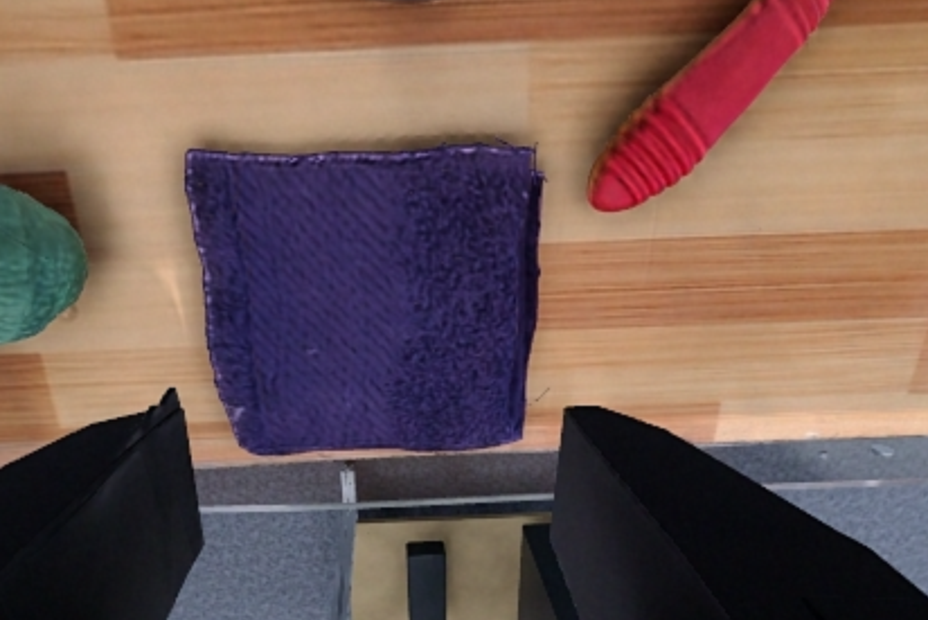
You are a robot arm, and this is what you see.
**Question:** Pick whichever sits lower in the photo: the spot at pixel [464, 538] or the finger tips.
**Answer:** the spot at pixel [464, 538]

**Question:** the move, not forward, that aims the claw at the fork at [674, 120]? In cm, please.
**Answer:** right 8.4 centimetres, up 4.9 centimetres

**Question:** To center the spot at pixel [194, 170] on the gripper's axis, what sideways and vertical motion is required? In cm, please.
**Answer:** left 5.9 centimetres, up 3.5 centimetres

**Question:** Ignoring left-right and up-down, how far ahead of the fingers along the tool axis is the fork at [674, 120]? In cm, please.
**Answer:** 10.3 centimetres

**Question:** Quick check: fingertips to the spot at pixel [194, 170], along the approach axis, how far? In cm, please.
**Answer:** 11.0 centimetres

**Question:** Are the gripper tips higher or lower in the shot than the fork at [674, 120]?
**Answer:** lower

